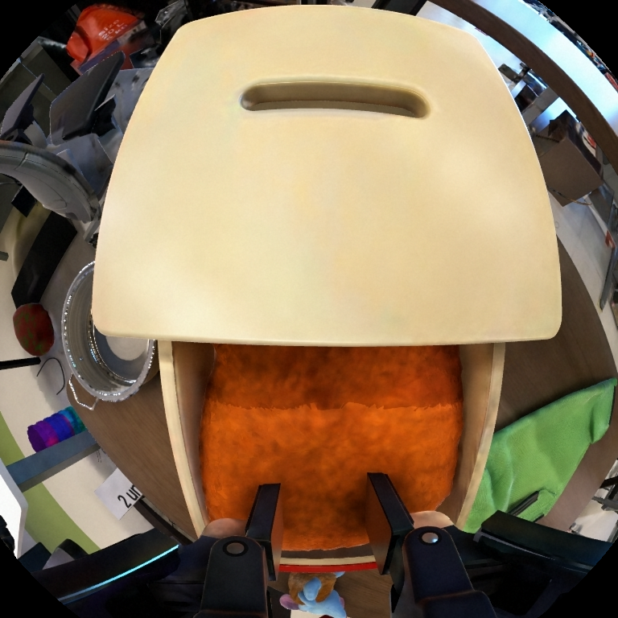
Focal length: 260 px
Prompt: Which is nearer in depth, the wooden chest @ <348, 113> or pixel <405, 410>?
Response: the wooden chest @ <348, 113>

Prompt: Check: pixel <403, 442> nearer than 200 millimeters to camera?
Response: yes

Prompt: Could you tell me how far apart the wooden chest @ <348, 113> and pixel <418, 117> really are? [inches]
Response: 1.1 inches

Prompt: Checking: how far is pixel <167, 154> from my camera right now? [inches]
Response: 2.4 inches

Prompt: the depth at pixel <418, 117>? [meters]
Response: 0.067 meters

